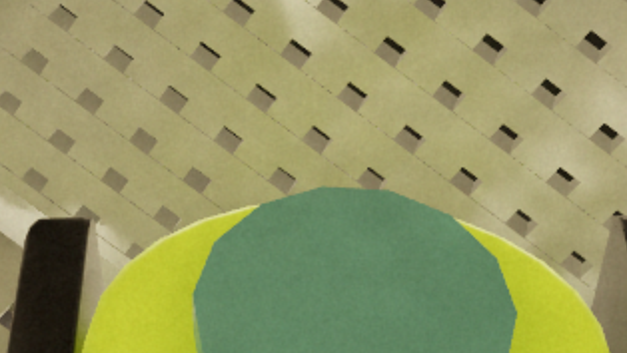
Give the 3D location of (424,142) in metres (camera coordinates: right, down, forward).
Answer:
(0.014, -0.004, 0.181)

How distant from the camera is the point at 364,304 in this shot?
0.118 meters

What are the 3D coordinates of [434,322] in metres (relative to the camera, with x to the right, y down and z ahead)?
(0.010, 0.012, 0.117)

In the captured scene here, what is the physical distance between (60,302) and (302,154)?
0.214 feet

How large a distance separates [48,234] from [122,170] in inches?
2.48

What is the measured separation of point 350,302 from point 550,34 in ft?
0.208

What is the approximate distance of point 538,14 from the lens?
169mm

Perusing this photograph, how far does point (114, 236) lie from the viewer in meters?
0.202

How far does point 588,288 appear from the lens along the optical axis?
0.607 feet

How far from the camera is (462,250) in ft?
0.403

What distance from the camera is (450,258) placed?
0.122 metres

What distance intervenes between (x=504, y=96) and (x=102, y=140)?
5.7 cm

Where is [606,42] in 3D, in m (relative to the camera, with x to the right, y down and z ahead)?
(0.036, -0.016, 0.172)

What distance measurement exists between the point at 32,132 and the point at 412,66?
56 millimetres

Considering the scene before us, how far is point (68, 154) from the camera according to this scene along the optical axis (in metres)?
0.197

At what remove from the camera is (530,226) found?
7.30 inches

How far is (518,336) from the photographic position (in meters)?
0.123

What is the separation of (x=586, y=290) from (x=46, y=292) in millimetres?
84
